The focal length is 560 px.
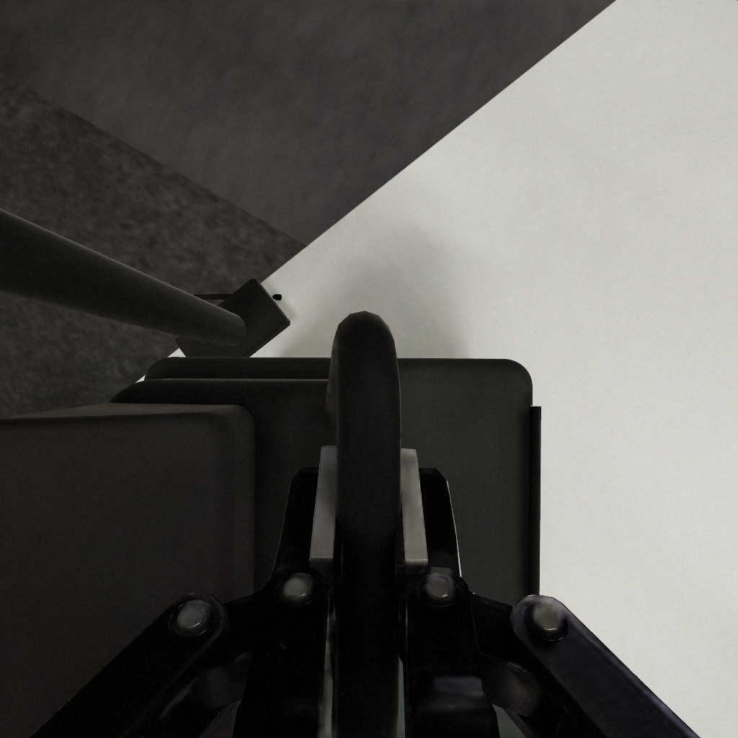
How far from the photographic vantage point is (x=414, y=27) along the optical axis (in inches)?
50.16

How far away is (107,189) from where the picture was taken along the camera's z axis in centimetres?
131.1

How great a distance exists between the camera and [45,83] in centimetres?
132.9

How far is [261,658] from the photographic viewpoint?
0.305ft

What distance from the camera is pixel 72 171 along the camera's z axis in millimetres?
1318

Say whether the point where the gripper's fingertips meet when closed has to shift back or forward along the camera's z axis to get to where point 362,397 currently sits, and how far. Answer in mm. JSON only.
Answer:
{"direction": "back", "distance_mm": 32}

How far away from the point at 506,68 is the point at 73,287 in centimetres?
127.8

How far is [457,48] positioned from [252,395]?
129.6cm

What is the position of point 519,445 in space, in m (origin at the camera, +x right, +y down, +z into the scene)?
(0.067, 0.034, 0.252)

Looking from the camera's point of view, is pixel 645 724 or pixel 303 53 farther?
pixel 303 53

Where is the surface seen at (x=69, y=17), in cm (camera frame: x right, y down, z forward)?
(-70.6, -82.9, 133.0)

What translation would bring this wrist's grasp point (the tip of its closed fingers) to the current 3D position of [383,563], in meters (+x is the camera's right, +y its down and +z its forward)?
(0.003, 0.013, -0.032)

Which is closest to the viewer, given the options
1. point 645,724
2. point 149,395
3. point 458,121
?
point 645,724

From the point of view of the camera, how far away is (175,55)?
4.297ft

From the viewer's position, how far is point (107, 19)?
1.323m

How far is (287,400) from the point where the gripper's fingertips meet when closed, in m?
0.083

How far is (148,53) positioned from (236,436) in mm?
1431

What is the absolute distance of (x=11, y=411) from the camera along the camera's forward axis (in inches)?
51.62

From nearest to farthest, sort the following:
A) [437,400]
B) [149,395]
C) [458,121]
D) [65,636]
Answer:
[65,636]
[149,395]
[437,400]
[458,121]

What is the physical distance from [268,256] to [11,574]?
1172 mm

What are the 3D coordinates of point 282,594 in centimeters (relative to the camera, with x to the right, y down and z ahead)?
(-1.6, 4.1, 10.2)

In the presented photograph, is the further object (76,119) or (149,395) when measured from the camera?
(76,119)

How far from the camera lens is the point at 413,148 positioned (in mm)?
1266

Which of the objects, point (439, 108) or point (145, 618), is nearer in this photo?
point (145, 618)

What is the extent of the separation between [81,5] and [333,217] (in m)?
0.789

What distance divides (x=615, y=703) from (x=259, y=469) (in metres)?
0.154

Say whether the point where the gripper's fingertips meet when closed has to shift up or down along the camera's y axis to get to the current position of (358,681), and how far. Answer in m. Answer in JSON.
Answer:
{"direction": "down", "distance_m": 0.037}
